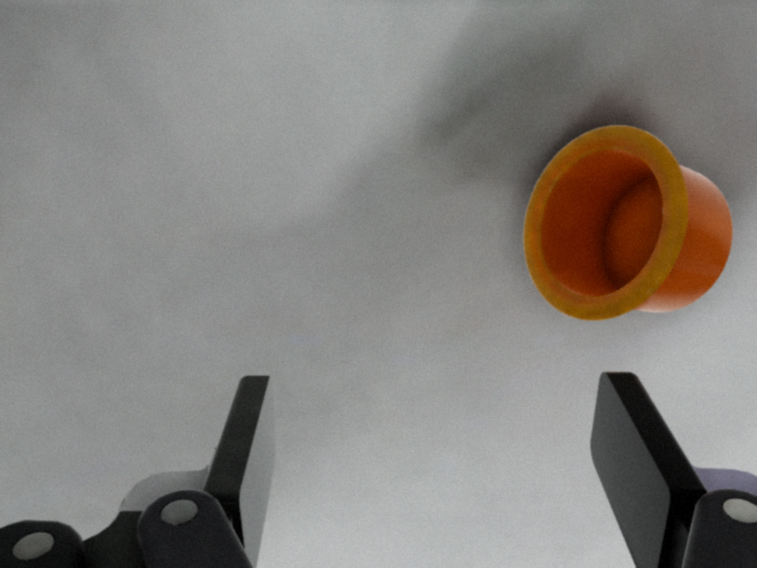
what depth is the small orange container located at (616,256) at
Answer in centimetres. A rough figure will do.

about 22 centimetres

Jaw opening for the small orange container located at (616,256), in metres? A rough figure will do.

about 0.05 metres

